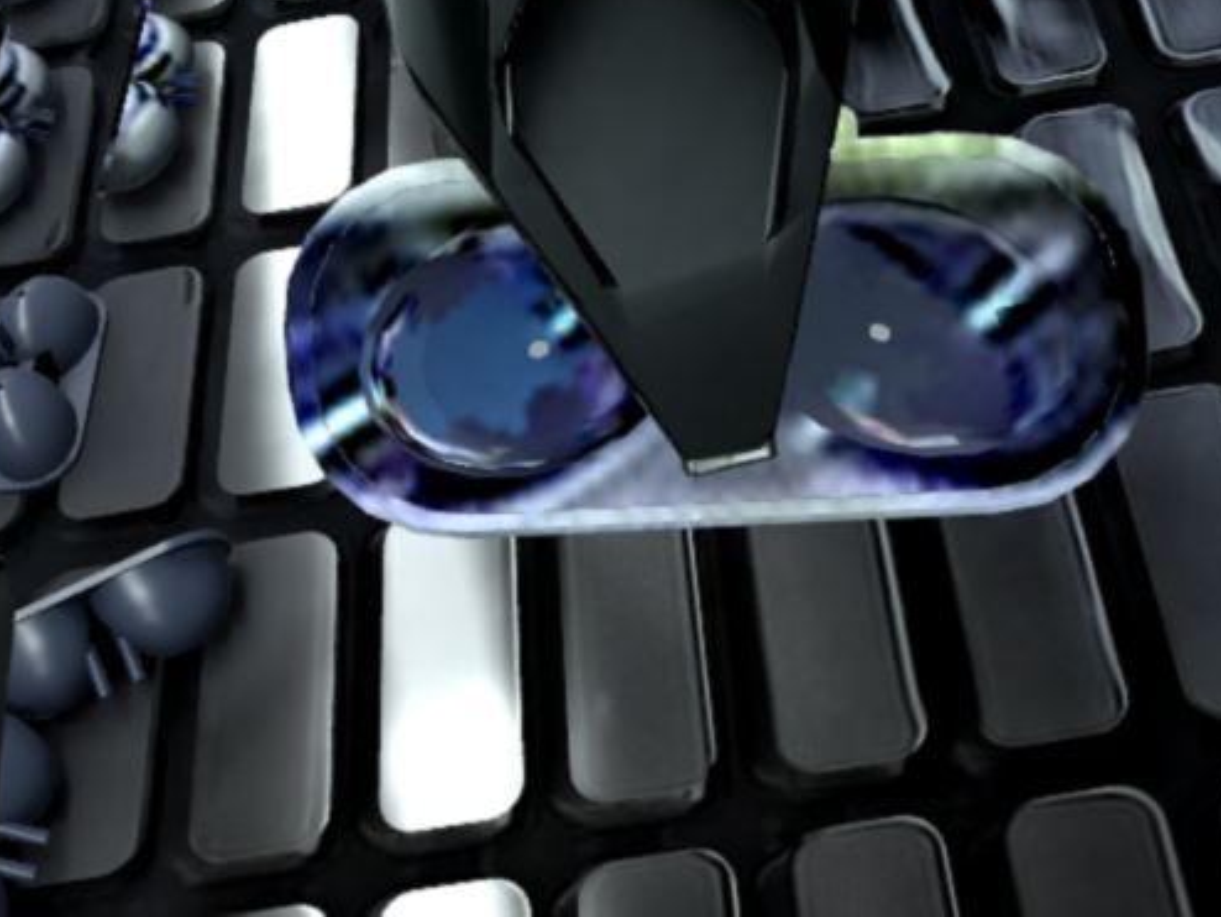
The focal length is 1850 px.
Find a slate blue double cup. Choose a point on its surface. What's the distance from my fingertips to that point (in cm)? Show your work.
Where the fingertips would meet: pixel (715, 529), depth ≈ 10.3 cm
Slate blue double cup: pixel (107, 609), depth ≈ 30.7 cm
Forward = object depth - fingertip depth = 30.7 - 10.3 = 20.4 cm
Right of the fingertips ≈ -8.9 cm
Down from the fingertips ≈ 2.5 cm
Total distance = √(forward² + right² + down²) = √(20.4² + (-8.9)² + 2.5²) = 22.4 cm
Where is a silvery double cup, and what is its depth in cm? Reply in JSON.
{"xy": [147, 90], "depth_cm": 38.9}
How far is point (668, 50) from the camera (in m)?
0.110
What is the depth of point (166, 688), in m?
0.321
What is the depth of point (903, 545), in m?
0.312
